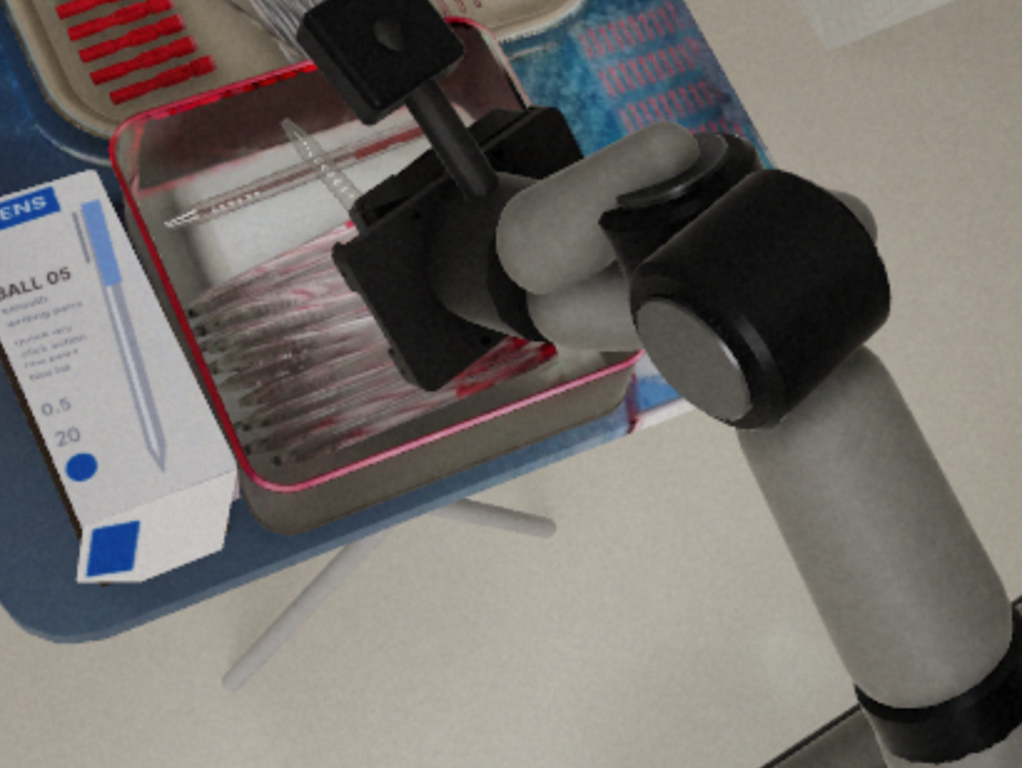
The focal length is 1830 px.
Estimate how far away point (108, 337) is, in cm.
70.9
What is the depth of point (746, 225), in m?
0.55
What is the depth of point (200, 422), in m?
0.70
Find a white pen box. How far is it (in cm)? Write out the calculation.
Position in the image: (98, 427)
Edges: (43, 184), (172, 568)
Size in pixels = sqrt((172 - 43)^2 + (568 - 184)^2) = 405 px
Real size: about 16.4 cm
Depth = focal length * real size / size in pixels = 1830 * 16.4 / 405 = 74.1 cm
